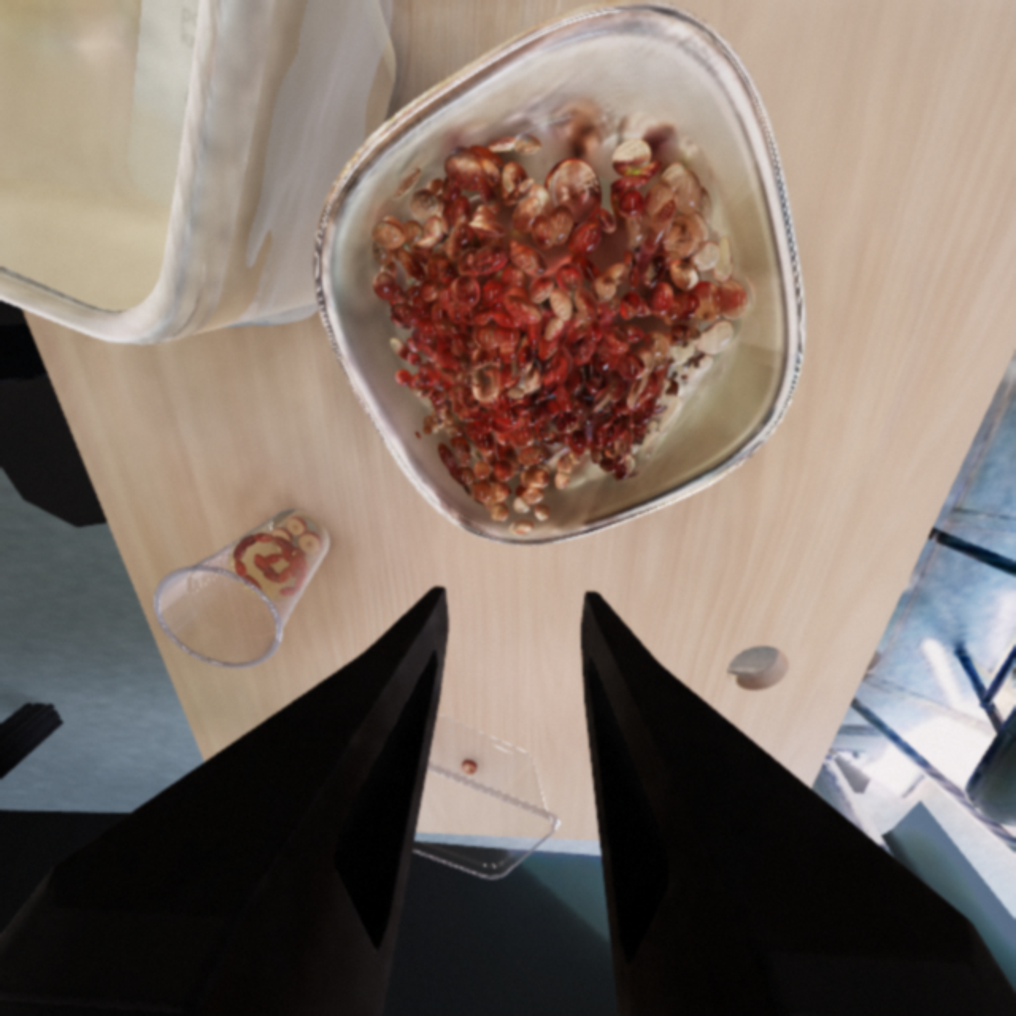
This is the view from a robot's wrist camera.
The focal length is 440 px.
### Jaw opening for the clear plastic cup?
The physical width of the clear plastic cup comes out to 6.5 cm.

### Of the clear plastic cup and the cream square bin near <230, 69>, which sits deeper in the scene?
Between the cream square bin near <230, 69> and the clear plastic cup, the one that lies farther from the camera is the clear plastic cup.

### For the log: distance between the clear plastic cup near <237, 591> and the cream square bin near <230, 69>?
The cream square bin near <230, 69> lies at a distance from the clear plastic cup near <237, 591> of about 26.9 cm.

